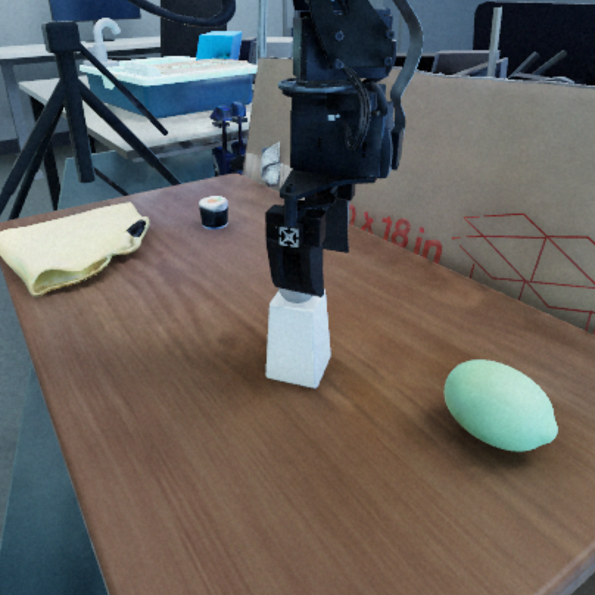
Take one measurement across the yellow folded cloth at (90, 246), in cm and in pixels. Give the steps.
Physical size ≈ 13.1 cm
Endpoints: (8, 266), (145, 234)
Apparent size = √((145 − 8)² + (266 − 234)²) = 141 px
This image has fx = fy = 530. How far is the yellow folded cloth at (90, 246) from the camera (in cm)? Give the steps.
Distance = focal length × physical size ÷ apparent size = 530 × 13.1 ÷ 141 = 49.2 cm
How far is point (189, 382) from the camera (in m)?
0.34
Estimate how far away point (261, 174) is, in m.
0.73
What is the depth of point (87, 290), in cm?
46.1
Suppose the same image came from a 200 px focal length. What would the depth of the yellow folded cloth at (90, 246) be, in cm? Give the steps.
Distance = focal length × physical size ÷ apparent size = 200 × 13.1 ÷ 141 = 18.6 cm
